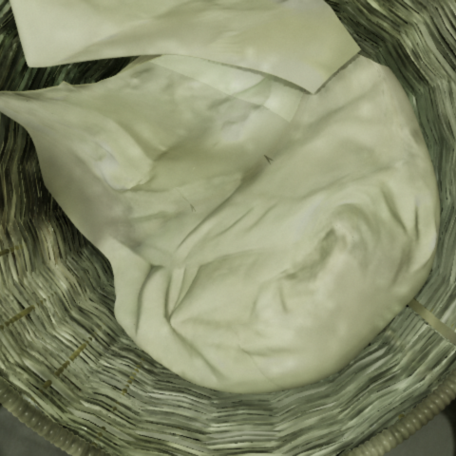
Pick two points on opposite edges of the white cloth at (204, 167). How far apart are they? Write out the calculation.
Real size ≈ 19.3 cm
Edges: (85, 237), (381, 65)
Apparent size = √((381 − 85)² + (237 − 65)²) = 342 px
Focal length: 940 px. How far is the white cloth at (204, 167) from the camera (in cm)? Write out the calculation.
Distance = focal length × real size / apparent size = 940 × 19.3 / 342 = 53.0 cm
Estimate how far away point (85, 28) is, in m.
0.414
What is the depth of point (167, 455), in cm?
44.3
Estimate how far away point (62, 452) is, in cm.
68.3
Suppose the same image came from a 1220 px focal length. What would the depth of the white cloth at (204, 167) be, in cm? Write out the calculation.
Distance = focal length × real size / apparent size = 1220 × 19.3 / 342 = 68.8 cm
